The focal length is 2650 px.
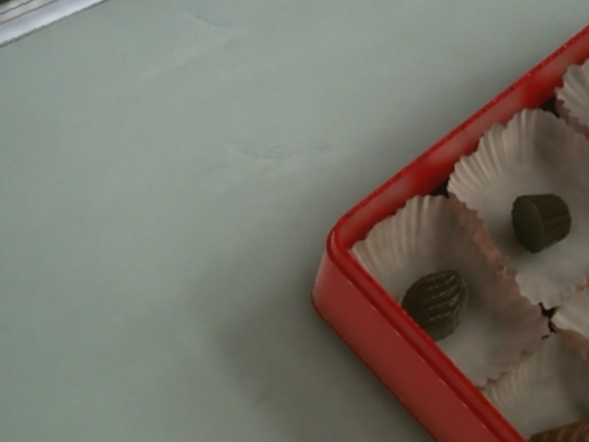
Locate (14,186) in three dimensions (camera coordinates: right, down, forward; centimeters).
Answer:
(-11.7, -1.4, 110.7)

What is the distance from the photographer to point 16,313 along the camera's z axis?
1.084 meters

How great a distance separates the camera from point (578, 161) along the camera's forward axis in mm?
1130

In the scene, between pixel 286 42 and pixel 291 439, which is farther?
pixel 286 42

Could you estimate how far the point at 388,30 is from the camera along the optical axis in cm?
115.7

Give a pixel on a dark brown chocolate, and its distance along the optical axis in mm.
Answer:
(546, 222), 1098 mm

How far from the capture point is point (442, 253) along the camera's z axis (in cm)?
111.2

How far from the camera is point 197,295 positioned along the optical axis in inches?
43.14

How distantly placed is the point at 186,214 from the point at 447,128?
0.121 m

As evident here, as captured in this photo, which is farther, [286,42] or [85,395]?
[286,42]

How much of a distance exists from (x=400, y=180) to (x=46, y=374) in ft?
0.537

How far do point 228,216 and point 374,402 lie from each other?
10.1 cm

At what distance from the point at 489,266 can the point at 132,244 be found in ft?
0.489

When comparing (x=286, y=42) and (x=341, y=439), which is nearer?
(x=341, y=439)

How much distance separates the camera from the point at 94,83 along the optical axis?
1.130 m

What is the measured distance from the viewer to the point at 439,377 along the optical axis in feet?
3.392

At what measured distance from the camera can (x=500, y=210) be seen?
1.125 m

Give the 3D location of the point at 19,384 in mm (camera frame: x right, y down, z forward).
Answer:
(-111, 66, 1072)
